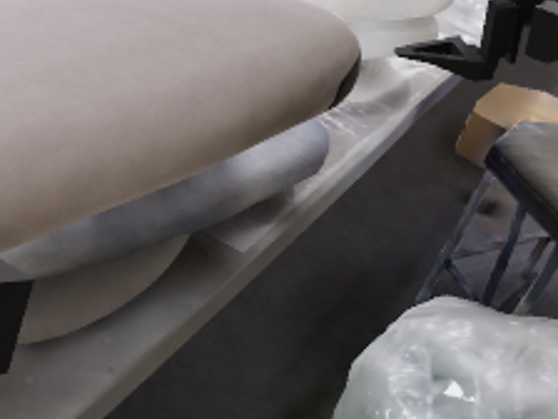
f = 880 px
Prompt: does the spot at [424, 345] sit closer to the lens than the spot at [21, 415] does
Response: no

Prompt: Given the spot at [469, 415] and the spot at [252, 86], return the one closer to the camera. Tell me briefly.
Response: Pretty sure it's the spot at [252, 86].

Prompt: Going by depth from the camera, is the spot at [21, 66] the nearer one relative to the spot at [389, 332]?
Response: yes

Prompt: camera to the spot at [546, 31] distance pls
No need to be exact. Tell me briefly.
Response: The depth is 31 inches.

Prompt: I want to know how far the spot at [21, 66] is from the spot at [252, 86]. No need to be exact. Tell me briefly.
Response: About 6 inches, straight-line.

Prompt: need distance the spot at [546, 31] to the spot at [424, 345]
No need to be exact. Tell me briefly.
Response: They're about 33 inches apart.

